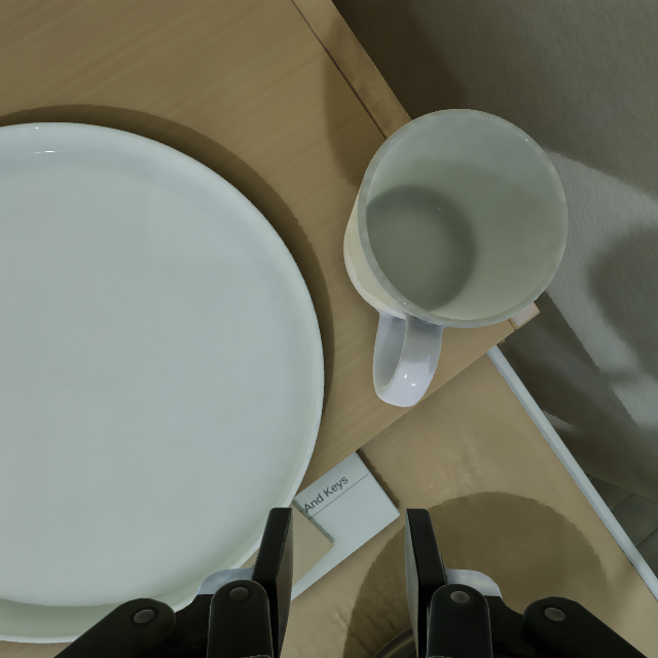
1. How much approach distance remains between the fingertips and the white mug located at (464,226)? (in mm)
Approximately 169mm.
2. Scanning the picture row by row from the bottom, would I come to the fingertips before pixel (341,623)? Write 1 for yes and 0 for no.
0.
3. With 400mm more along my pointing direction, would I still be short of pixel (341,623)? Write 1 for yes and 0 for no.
0
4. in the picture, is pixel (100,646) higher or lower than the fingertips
Lower.
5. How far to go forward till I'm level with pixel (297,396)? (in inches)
Approximately 6in.
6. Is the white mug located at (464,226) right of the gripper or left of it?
Right.
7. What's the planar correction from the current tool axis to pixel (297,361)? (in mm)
Left: 28mm; up: 21mm.
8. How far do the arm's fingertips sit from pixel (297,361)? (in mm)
Approximately 150mm.
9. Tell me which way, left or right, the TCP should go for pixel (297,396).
Left.
